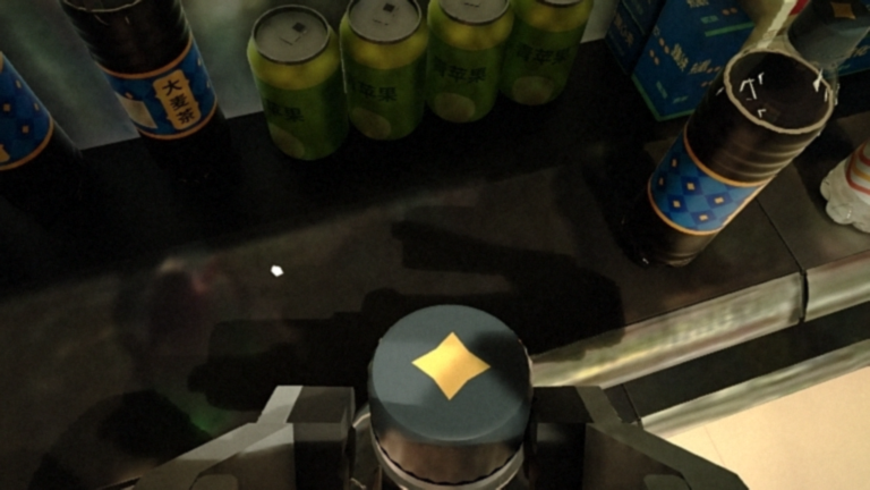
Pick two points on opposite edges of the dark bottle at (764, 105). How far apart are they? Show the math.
Physical size ≈ 21.6 cm
Endpoints: (628, 242), (865, 5)
Size in the image = √((865 - 628)² + (242 - 5)²) = 335 px
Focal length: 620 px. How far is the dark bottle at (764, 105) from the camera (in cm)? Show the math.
Distance from the camera = focal length × physical size / size in the image = 620 × 21.6 / 335 = 40.0 cm
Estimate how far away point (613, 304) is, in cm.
47.6
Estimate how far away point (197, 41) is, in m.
0.456
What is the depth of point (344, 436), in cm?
10.8
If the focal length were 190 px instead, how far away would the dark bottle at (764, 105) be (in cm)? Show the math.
Distance from the camera = focal length × physical size / size in the image = 190 × 21.6 / 335 = 12.3 cm
